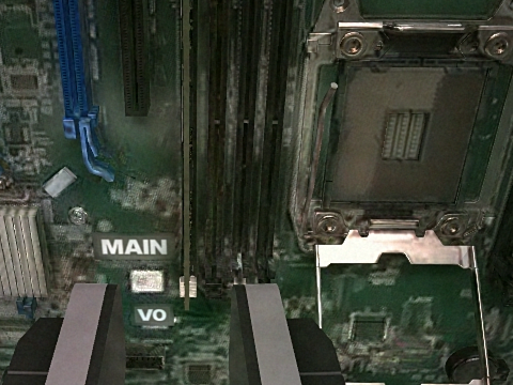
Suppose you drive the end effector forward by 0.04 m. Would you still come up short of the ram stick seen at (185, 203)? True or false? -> true
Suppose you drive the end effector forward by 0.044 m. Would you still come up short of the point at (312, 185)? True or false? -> true
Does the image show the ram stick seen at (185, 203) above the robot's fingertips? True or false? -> True.
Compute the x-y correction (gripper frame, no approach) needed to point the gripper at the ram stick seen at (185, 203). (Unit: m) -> Move the gripper 0.001 m to the right and 0.034 m down.
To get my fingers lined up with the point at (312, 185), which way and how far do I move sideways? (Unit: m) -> Just about 0.044 m to the right.
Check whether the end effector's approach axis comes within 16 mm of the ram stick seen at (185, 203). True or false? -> false
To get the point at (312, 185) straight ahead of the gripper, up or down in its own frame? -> To aim directly at the point at (312, 185), the end effector must shift, in its own frame, down.
